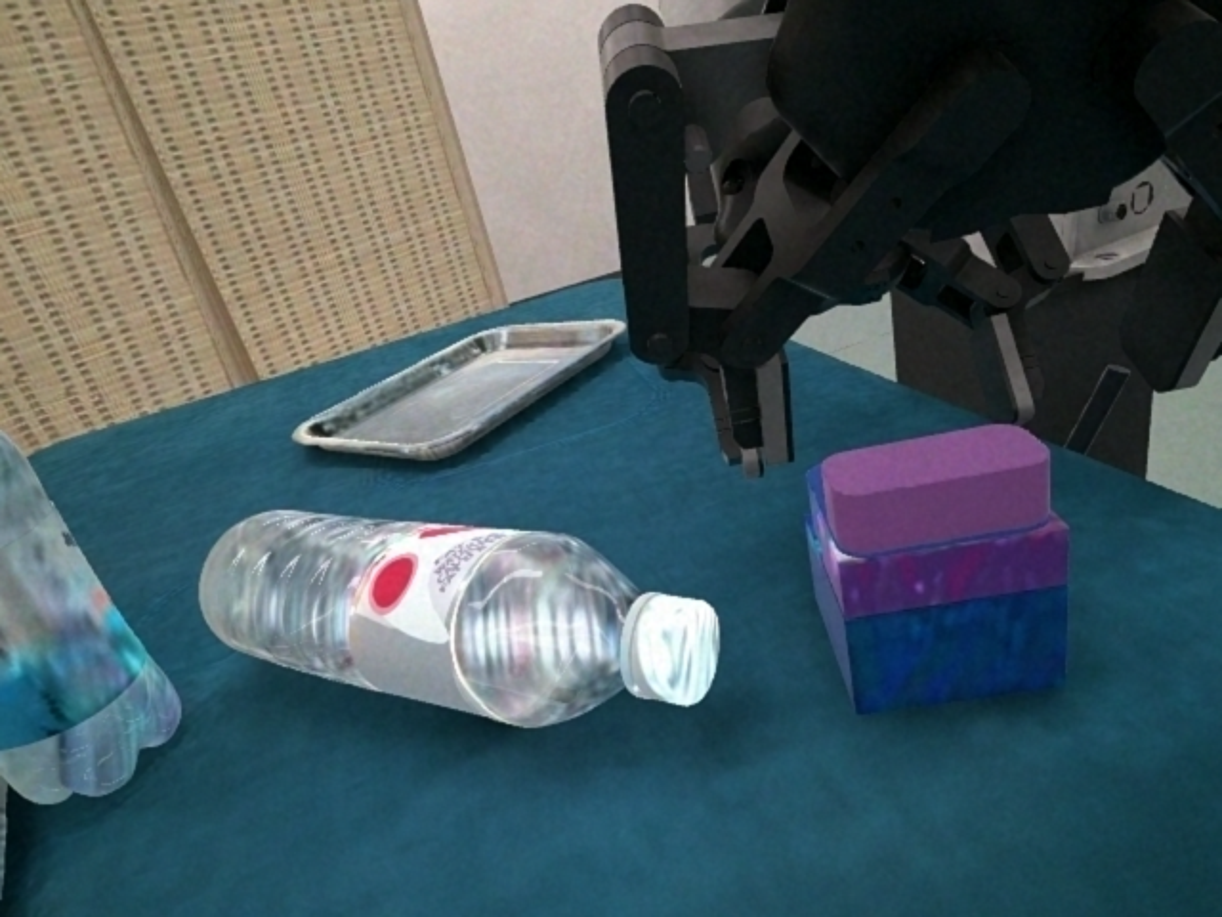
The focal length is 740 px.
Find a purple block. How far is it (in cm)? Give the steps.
Position in the image: (881, 488)
Edges: (928, 435), (954, 601)
Span in pixels = sqrt((954 - 928)^2 + (601 - 435)^2) = 168 px
Real span ≈ 4.9 cm
Distance from the camera = focal length * real span / span in pixels = 740 * 4.9 / 168 = 21.6 cm
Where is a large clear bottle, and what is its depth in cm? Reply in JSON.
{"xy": [491, 616], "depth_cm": 22.6}
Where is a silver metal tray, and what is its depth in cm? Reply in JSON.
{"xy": [497, 384], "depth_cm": 62.9}
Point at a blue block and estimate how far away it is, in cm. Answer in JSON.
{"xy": [997, 648], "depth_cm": 21.9}
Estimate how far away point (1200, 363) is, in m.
0.165
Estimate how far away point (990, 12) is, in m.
0.107
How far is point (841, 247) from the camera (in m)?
0.129
